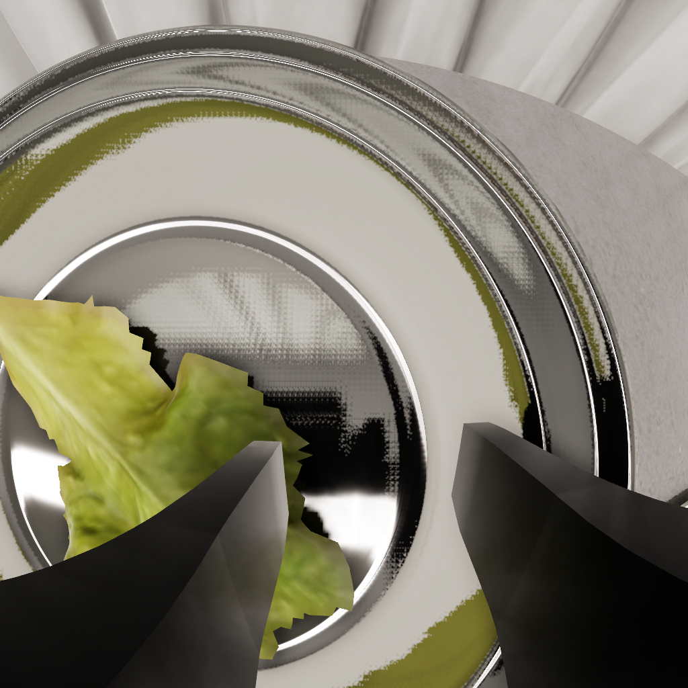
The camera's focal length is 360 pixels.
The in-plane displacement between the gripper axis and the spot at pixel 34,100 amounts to 4.2in left and 4.2in up.
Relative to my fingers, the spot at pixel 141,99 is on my left.
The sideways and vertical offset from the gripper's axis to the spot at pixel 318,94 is 0.5in left and 3.5in up.
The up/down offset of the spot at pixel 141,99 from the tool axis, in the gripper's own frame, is 3.8in up.
